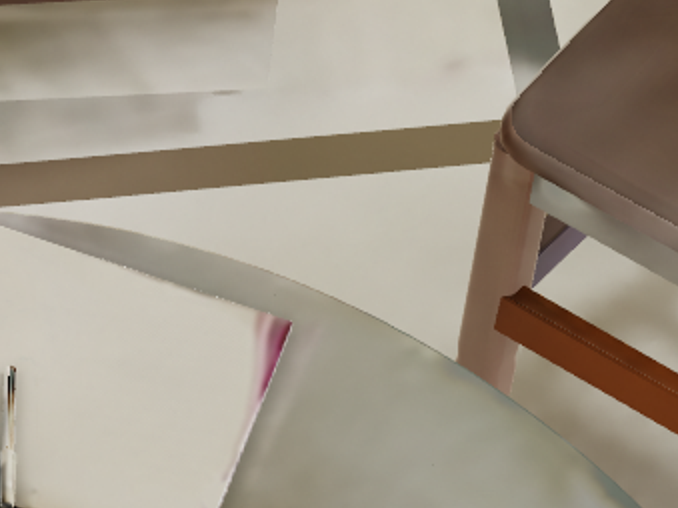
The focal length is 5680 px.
Looking at this photo, what's the depth of point (331, 393)? (Unit: m) No need to be exact.

3.8

Looking at this photo, what's the depth of the white file located at (131, 397)? (Unit: m) No need to be exact.

3.8

Looking at this photo, what's the depth of point (461, 33)? (Unit: m) No need to be exact.

5.1

Looking at this photo, what's the depth of point (163, 131)? (Unit: m) No need to be exact.

5.0

Looking at this photo, what's the depth of point (359, 247)? (Unit: m) No need to be exact.

4.9

Looking at this photo, what's the depth of point (531, 109)? (Unit: m) No need to be exact.

4.4

Need depth of point (117, 313) from the camera. (Unit: m) No need to be exact.

3.8

